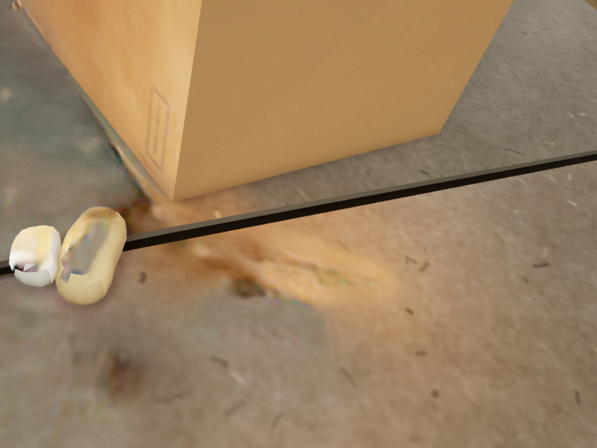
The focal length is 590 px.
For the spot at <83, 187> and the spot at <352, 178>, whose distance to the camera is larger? the spot at <352, 178>
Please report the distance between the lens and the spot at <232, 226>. 55.0cm
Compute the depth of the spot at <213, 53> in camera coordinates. 42.8cm
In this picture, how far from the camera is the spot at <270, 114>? 51.6cm
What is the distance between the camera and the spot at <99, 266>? 42.4cm
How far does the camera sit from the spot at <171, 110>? 47.3cm
